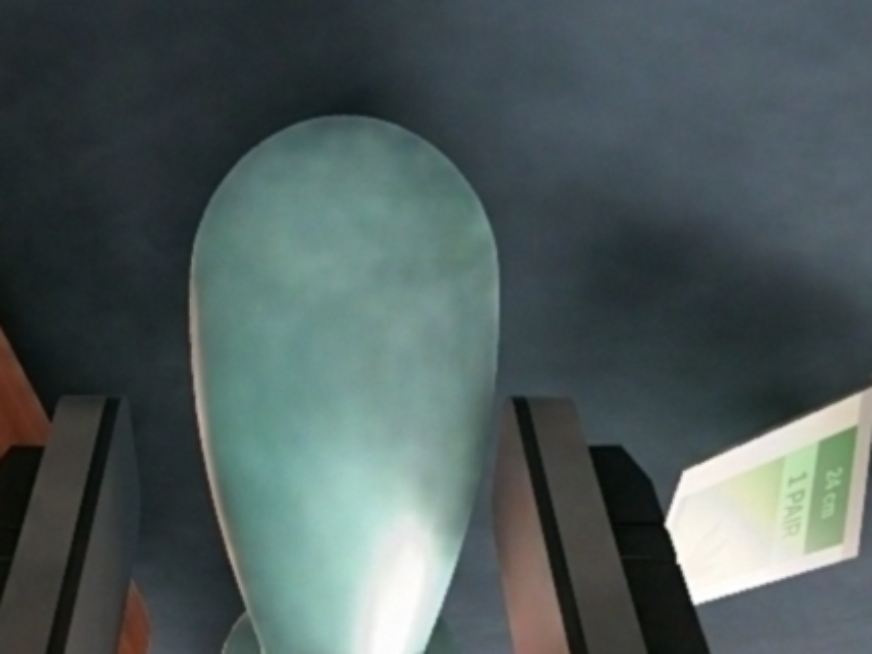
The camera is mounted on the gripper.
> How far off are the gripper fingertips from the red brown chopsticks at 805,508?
Close to 0.065 metres.
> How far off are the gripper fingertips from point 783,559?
Close to 0.067 metres.
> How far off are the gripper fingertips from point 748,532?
Close to 0.058 metres.
